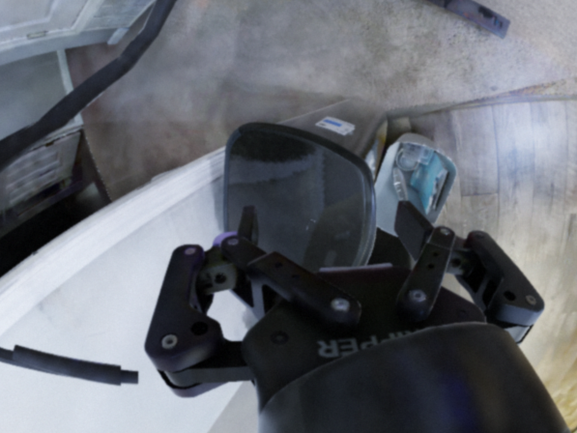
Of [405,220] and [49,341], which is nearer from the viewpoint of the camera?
[405,220]

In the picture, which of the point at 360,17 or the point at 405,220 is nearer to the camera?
the point at 405,220

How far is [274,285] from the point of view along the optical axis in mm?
87

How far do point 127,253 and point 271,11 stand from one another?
0.98 metres

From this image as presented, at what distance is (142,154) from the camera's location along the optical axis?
159.9 cm

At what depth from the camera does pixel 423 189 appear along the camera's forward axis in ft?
2.81

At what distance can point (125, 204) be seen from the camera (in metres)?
0.53

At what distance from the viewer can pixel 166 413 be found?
1.740ft

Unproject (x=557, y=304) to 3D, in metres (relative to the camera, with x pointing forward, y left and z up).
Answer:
(0.826, -1.315, -0.440)

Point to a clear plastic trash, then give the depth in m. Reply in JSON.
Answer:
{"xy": [400, 181], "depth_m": 0.889}

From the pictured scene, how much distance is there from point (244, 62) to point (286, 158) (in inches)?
32.00

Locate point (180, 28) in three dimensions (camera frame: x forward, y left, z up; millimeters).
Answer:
(1043, 533, 913)

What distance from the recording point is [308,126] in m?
0.50

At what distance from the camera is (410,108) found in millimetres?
835

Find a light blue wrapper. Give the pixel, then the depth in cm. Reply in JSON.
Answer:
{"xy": [437, 172], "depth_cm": 70.0}

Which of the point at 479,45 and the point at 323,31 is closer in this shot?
the point at 479,45

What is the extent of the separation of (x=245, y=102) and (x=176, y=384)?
1178 millimetres

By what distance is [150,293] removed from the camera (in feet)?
1.86

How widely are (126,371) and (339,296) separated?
0.07 m
